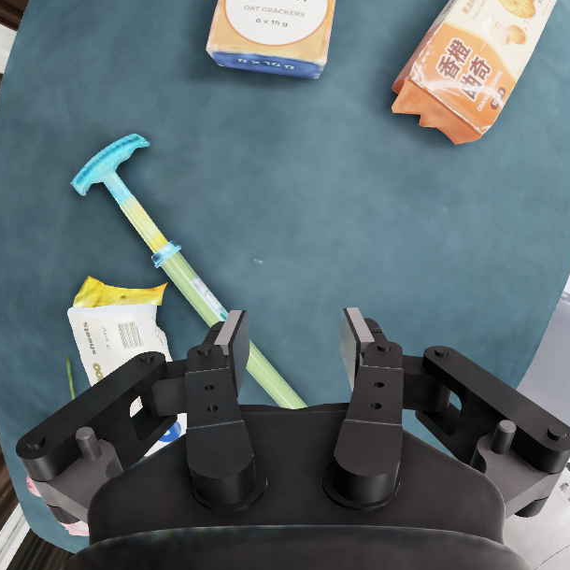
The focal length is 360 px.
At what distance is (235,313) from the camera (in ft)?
0.49

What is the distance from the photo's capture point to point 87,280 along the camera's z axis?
1.070 feet

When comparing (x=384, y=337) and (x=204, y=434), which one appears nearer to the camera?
(x=204, y=434)

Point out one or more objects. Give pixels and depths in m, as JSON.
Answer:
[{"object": "orange biscuit box", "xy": [477, 49], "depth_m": 0.233}]

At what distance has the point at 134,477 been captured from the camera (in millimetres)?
61

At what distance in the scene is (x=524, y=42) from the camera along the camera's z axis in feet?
0.74

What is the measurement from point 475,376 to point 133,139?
12.79 inches

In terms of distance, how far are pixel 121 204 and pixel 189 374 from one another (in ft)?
0.87

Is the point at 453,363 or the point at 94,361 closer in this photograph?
the point at 453,363

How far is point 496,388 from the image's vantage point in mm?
84

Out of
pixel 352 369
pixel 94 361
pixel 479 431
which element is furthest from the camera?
pixel 94 361

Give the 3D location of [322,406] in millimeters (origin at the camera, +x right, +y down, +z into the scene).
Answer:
(10, 31, 87)

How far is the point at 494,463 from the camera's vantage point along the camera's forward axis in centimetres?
6.6

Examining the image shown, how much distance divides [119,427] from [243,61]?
29.0 centimetres

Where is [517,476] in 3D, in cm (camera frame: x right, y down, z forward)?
(5.2, 4.3, 6.1)

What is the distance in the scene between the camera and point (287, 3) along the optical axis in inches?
8.99

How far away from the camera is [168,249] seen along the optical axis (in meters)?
0.31

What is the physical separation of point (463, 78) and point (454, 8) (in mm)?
68
